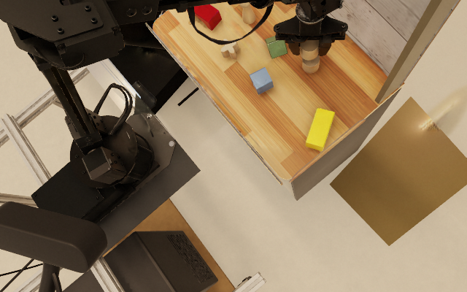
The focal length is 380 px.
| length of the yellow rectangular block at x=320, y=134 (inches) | 2.6 |
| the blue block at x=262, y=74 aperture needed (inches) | 1.2 |
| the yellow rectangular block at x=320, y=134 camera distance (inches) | 23.3 |
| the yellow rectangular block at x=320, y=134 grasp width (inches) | 1.1 |
